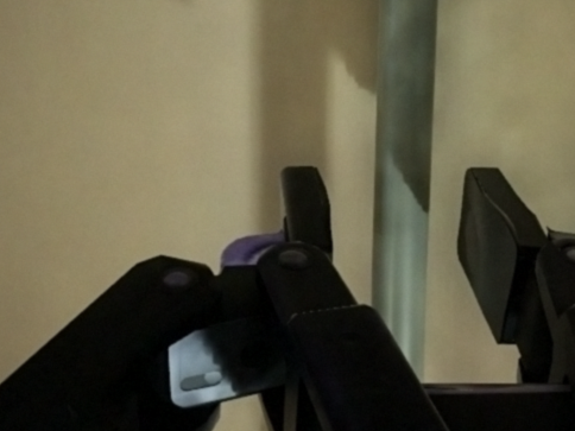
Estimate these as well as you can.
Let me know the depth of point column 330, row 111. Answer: 20.5 centimeters
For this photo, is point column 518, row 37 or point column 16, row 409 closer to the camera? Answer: point column 16, row 409
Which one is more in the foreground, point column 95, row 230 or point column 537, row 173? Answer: point column 537, row 173
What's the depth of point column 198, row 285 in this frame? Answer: 11.8 centimeters
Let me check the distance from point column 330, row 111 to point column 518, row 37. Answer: 4.9 centimeters
